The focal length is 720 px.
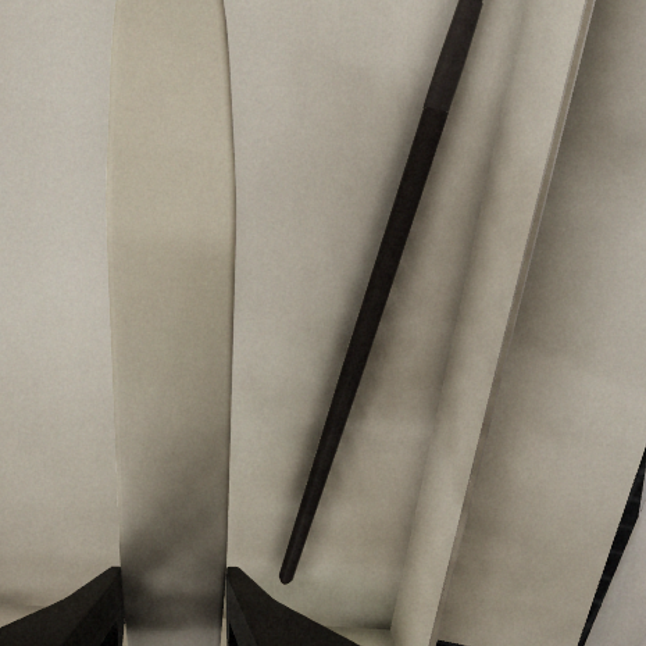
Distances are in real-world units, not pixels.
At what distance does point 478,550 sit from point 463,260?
0.096 m

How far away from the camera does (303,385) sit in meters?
0.223

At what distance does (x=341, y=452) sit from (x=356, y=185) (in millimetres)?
80

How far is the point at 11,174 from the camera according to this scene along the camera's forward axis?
0.643ft

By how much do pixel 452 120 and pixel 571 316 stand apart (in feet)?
0.214

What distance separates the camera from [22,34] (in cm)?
18.9

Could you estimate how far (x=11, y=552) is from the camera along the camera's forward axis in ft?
0.725

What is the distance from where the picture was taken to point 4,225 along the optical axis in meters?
0.198

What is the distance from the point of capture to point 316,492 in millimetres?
225

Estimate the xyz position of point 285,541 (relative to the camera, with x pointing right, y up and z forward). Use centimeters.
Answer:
(-1.3, -7.3, 23.5)

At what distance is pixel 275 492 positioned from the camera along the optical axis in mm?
230

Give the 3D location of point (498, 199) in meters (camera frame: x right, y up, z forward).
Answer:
(0.044, 0.030, 0.207)

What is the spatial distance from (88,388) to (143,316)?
0.268 feet

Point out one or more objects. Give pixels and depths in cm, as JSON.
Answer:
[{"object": "pale flat strip", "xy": [161, 477], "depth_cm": 15.1}, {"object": "thin dark rod", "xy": [321, 468], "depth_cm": 22.3}]

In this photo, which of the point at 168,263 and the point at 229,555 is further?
the point at 229,555

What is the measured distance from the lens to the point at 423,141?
20.5 centimetres
